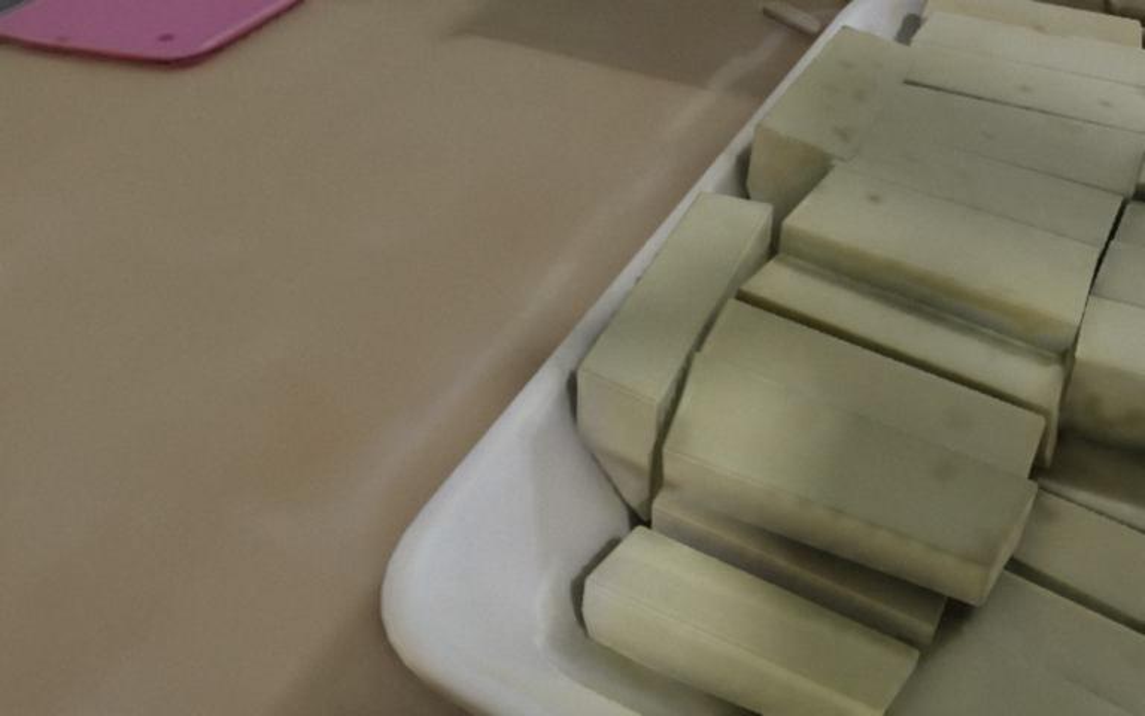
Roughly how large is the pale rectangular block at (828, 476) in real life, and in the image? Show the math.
Physical size ≈ 5.3 cm
Endpoints: (672, 419), (1016, 545)
Size in the image = √((1016 - 672)² + (545 - 419)²) = 366 px
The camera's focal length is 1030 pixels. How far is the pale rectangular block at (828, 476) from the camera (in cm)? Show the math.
Depth = focal length · physical size / size in the image = 1030 · 5.3 / 366 = 14.9 cm
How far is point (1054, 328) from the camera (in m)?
0.177
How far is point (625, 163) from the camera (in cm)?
28.8
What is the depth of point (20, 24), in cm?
35.9
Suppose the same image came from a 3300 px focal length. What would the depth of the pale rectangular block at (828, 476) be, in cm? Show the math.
Depth = focal length · physical size / size in the image = 3300 · 5.3 / 366 = 47.8 cm
